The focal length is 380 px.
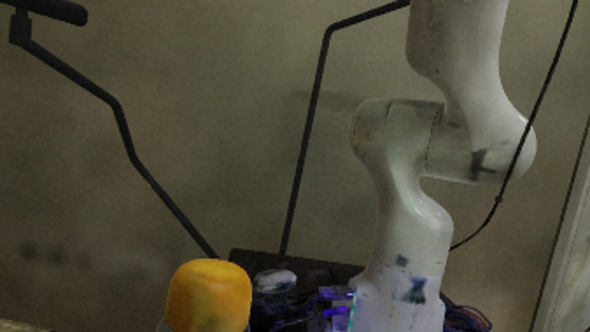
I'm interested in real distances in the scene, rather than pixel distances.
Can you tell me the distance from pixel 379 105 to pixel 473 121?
133 millimetres

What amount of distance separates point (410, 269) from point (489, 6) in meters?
0.34

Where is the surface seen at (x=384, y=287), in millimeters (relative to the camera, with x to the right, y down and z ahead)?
(131, 180, 553)

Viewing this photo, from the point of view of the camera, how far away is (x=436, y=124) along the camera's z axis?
524 mm

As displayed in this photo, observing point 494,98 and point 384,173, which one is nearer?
point 494,98

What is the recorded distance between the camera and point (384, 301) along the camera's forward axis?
0.55 m

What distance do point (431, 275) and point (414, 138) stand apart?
0.20m

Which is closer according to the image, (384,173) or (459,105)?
(459,105)

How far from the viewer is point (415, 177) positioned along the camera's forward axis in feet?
1.84

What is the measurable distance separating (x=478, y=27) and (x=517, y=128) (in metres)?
0.14

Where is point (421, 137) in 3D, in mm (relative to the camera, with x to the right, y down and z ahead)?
(172, -38, 530)

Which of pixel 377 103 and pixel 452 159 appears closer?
pixel 452 159

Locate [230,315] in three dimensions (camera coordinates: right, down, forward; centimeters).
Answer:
(-2.6, 6.0, 14.7)

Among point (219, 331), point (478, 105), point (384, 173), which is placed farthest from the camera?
point (384, 173)

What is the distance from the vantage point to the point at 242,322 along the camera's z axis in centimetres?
15.3

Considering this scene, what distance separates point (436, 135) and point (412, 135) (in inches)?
1.24

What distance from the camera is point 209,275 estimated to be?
0.491ft

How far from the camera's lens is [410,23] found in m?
0.49

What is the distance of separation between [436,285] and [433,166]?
17.5 centimetres

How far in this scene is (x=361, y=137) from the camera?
572 mm

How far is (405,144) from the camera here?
0.54 metres

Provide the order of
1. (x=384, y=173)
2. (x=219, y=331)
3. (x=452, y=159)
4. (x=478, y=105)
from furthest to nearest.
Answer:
(x=384, y=173) > (x=452, y=159) > (x=478, y=105) > (x=219, y=331)

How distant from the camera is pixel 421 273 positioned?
21.13 inches
